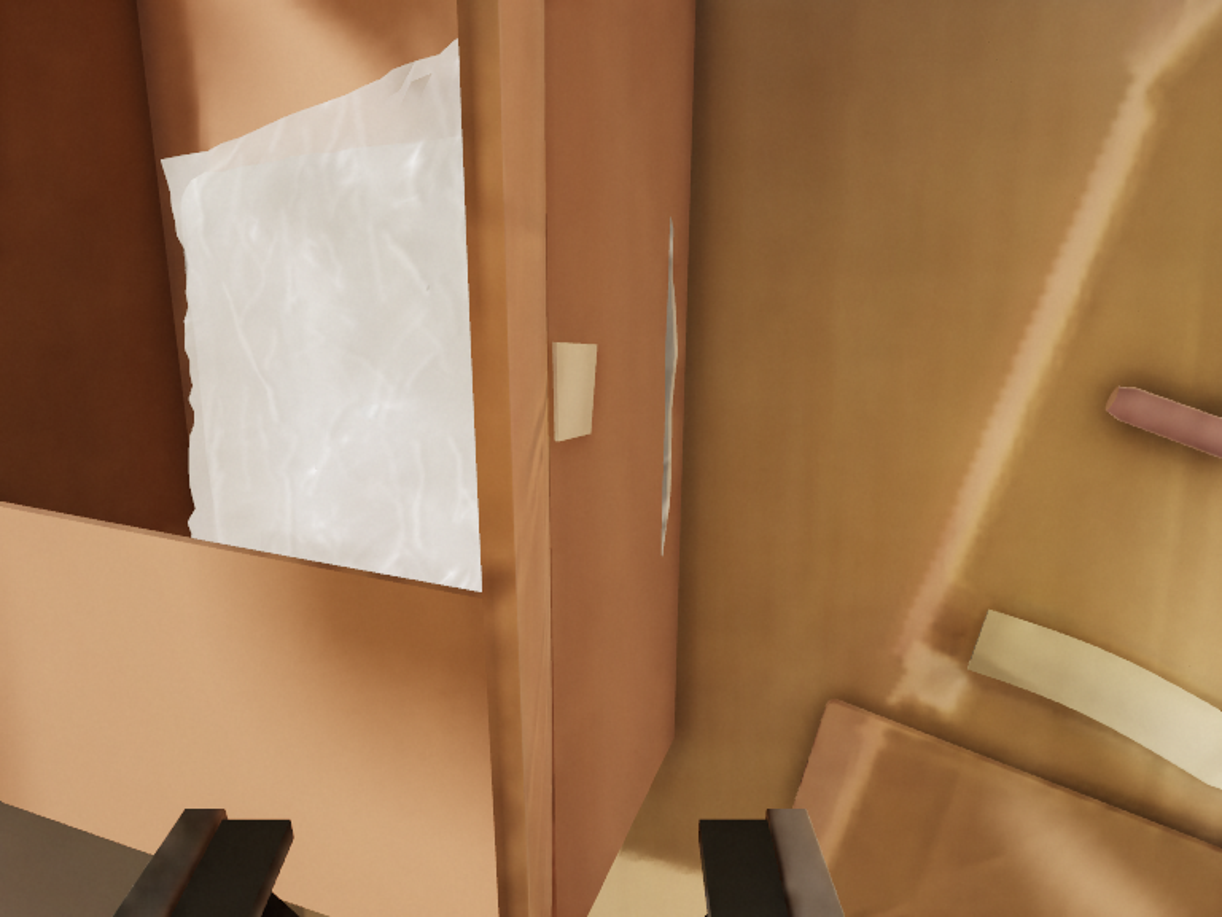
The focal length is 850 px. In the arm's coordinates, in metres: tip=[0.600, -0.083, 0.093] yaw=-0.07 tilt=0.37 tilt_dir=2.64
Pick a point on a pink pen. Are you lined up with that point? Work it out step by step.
Pink pen: at (1208, 427)
Spot straight below the gripper: (513, 851)
Gap right in the image ≈ 0.108 m
Gap up in the image ≈ 0.028 m
Image right, in the arm's axes = (cos(yaw), sin(yaw)) = (cos(-0.07), sin(-0.07)) = (0.998, -0.070)
Image up, in the arm's axes = (-sin(yaw), cos(yaw)) = (0.070, 0.998)
Move = gap right × image right + gap up × image up = 0.108 × (0.998, -0.070) + 0.028 × (0.070, 0.998) = (0.110, 0.020) m
New position = tip + move = (0.600, -0.083) + (0.110, 0.020) = (0.710, -0.063) m
Length of the move = √(0.110² + 0.020²) = 0.112 m
Lined up (within 0.02 m)? 0.112 ≥ 0.02, so no
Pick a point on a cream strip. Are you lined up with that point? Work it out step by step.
Cream strip: at (1050, 658)
Spot straight below the gripper: (513, 851)
Gap right in the image ≈ 0.084 m
Gap up in the image ≈ -0.040 m (measured parallel to the ground, though from here the point appears above the landing spot)
Image right, in the arm's axes = (cos(yaw), sin(yaw)) = (cos(-0.07), sin(-0.07)) = (0.998, -0.070)
Image up, in the arm's axes = (-sin(yaw), cos(yaw)) = (0.070, 0.998)
Move = gap right × image right + gap up × image up = 0.084 × (0.998, -0.070) + (-0.040) × (0.070, 0.998) = (0.081, -0.046) m
New position = tip + move = (0.600, -0.083) + (0.081, -0.046) = (0.681, -0.129) m
Length of the move = √(0.081² + (-0.046)²) = 0.093 m
Lined up (within 0.02 m)? 0.093 ≥ 0.02, so no
